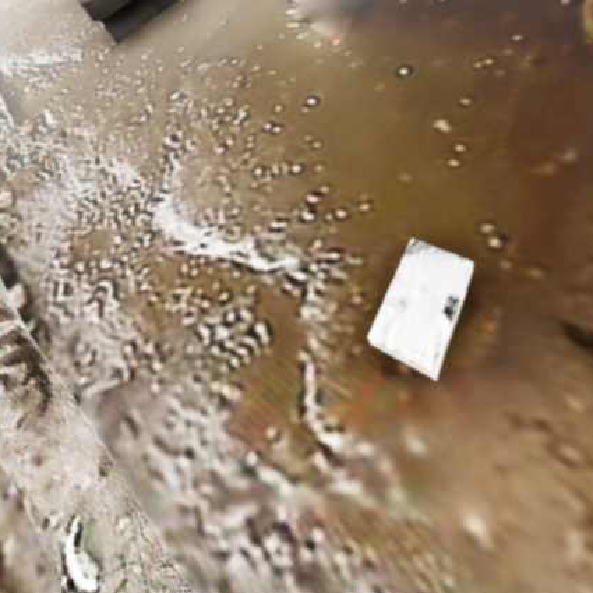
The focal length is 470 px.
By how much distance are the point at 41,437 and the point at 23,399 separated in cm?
1.7

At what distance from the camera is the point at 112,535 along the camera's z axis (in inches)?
5.32

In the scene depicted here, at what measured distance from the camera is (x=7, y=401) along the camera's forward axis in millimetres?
169

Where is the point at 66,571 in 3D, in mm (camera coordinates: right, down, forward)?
(-64, 77, 133)

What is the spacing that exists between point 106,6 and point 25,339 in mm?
185

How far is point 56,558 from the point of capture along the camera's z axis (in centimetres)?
13.6

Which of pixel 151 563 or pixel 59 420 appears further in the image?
pixel 59 420

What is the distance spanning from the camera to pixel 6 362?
0.577 feet

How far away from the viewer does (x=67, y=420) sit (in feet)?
0.528

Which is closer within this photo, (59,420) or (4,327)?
(59,420)

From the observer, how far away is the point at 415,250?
13.7 cm

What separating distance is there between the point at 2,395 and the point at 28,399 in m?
0.011

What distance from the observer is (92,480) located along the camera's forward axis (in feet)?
0.481

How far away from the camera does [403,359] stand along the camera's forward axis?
0.125 m

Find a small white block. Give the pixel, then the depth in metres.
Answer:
(419, 283), 0.131 metres

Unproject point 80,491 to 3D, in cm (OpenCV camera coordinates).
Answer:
(-6.6, 6.0, 14.6)

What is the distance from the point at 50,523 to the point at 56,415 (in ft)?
0.116

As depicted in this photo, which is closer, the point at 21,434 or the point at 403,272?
the point at 403,272
